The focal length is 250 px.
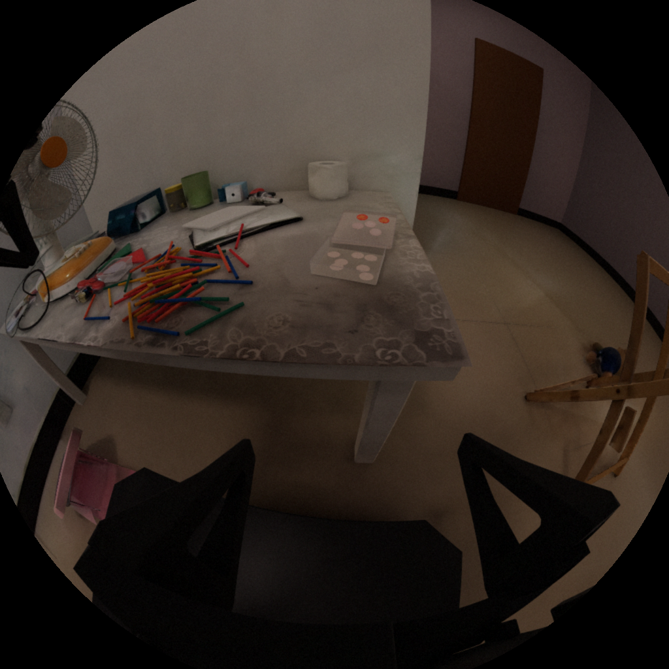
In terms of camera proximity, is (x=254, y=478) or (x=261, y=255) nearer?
(x=261, y=255)

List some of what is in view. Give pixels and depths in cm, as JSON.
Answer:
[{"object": "translucent plastic box", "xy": [361, 228], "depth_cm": 37.4}, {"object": "green cup", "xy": [195, 185], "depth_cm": 51.8}, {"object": "folding wooden stand", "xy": [546, 392], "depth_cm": 55.3}, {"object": "white paper roll", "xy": [328, 174], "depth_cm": 50.4}]

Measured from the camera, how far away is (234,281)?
297 mm

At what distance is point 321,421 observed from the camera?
2.143 ft

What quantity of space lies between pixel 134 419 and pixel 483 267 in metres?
1.806

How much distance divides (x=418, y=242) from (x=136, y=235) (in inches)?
27.74

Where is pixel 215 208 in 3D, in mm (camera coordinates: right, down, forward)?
(-320, -338, 558)

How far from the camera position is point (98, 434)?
1.784ft

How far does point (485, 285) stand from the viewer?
112.4cm

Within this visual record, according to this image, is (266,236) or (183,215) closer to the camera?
(266,236)

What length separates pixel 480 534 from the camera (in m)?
0.069

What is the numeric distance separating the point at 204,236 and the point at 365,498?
66.7 centimetres

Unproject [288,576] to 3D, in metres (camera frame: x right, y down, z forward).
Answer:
(-0.063, 0.333, 0.223)

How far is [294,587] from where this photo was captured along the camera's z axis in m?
0.212

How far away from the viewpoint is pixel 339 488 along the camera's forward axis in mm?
526

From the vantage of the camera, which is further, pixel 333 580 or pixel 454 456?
pixel 454 456

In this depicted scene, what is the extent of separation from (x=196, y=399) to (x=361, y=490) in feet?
1.821

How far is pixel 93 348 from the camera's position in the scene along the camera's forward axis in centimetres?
23.6
